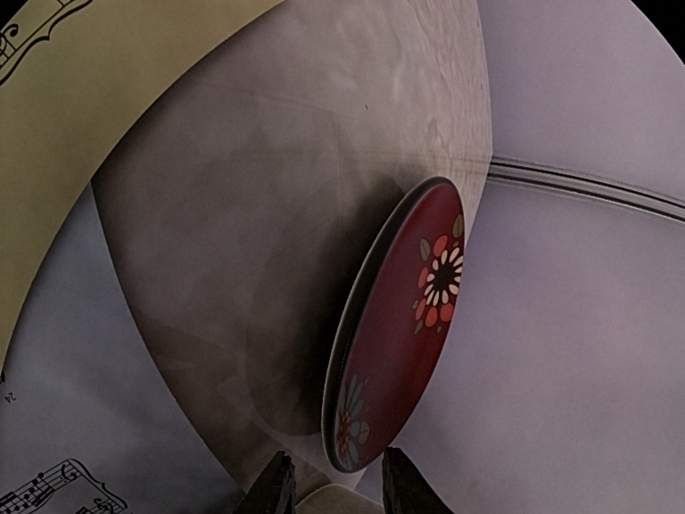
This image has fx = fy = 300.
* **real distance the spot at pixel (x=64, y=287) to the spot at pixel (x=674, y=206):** 614 millimetres.
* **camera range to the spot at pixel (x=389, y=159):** 122 millimetres.
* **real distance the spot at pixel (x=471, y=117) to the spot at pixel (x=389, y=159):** 178 millimetres.
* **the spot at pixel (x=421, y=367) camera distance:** 201 millimetres.
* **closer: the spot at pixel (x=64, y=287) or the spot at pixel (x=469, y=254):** The spot at pixel (x=64, y=287).
